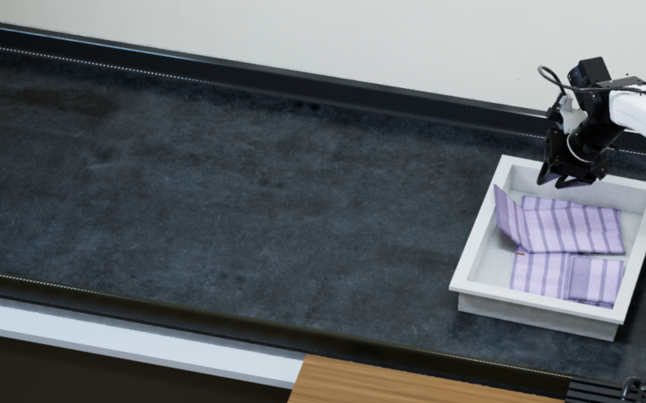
I want to know how far the surface at [246, 161] is from the camera. Use cm. Roughly is fine. Say it as you would aloud.
=> Four hundred seventy-five centimetres.
Checking: how far is the surface at [243, 324] from the surface at [285, 248]? Use cm. Roughly is fine. Say it as you would aloud.
=> Nineteen centimetres.
Please report the distance between the lens and the surface at [243, 324]. Use cm. Roughly is fine. Say it as you would aloud.
=> Four hundred forty-two centimetres.
distance camera the surface at [507, 257]
Use cm. Roughly is fine. Say it as you would aloud.
=> Four hundred fifty-five centimetres.
How far is the surface at [468, 401] from where the picture was taken? Use cm. Roughly is fine. Say it as you would aloud.
=> Four hundred twenty-nine centimetres.
